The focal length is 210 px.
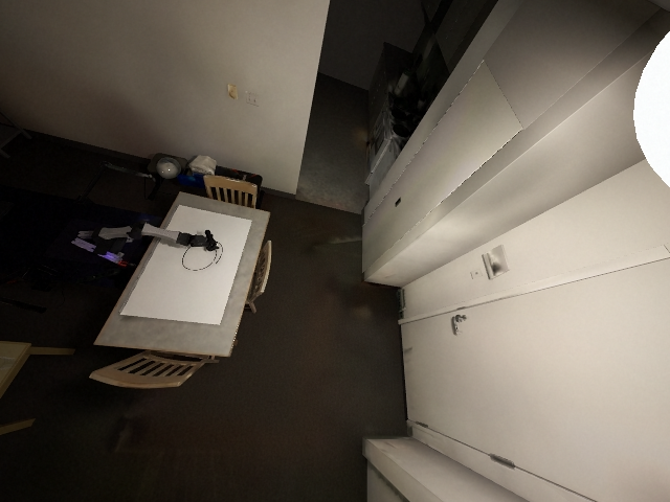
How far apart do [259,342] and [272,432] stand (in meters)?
0.763

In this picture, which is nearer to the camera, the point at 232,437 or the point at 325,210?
the point at 232,437

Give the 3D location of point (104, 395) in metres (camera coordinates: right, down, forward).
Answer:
(-1.843, 1.158, 1.688)

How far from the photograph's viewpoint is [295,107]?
1.937 metres

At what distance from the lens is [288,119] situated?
6.702ft

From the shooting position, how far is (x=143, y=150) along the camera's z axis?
2477mm

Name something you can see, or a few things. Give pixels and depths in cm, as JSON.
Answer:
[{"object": "white cloth", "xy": [210, 163], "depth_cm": 228.3}, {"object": "whiteboard", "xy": [161, 288], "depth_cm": 146.0}, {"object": "shiny grey dome", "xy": [165, 169], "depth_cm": 213.2}, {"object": "wooden chair", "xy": [124, 379], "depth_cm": 113.8}]

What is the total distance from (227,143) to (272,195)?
2.698 ft

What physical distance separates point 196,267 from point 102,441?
1486 millimetres

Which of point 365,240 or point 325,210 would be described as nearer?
point 365,240

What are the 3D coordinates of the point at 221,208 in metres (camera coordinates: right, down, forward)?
(-0.994, -0.371, 1.851)

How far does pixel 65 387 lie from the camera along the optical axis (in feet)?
5.417

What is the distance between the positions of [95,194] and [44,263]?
1.425m

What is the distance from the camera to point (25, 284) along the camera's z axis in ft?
6.071

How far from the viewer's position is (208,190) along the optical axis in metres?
1.889

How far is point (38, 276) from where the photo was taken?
4.372 feet

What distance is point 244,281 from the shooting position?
163.5 cm

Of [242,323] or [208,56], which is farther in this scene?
[242,323]
